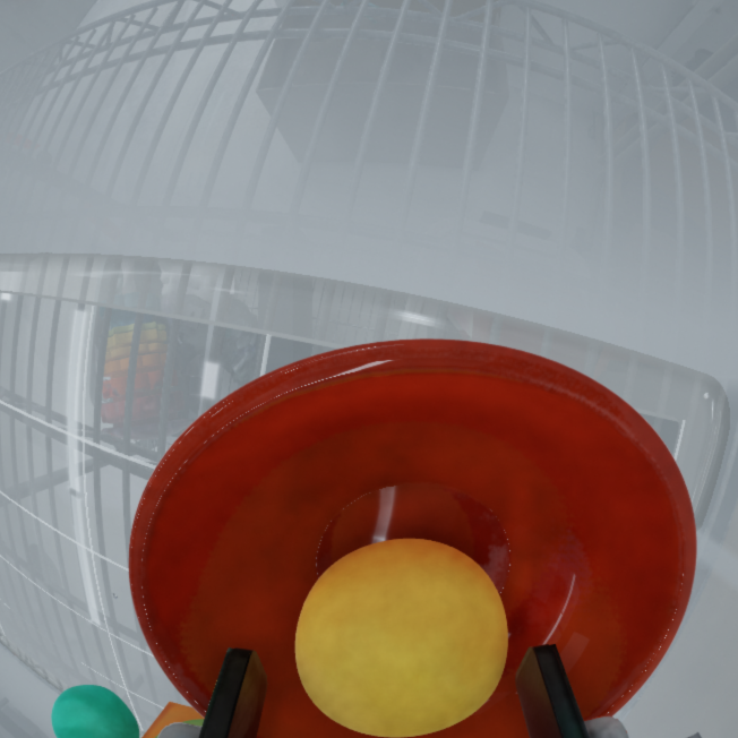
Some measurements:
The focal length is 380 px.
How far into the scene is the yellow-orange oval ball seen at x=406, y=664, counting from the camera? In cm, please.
6
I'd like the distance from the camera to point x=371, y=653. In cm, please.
7
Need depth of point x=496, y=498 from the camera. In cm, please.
12
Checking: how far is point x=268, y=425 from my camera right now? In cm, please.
8
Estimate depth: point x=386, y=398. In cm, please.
9
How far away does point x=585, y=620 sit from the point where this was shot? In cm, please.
10
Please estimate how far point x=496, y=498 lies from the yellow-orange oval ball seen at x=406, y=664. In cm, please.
7
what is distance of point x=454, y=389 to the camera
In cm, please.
8
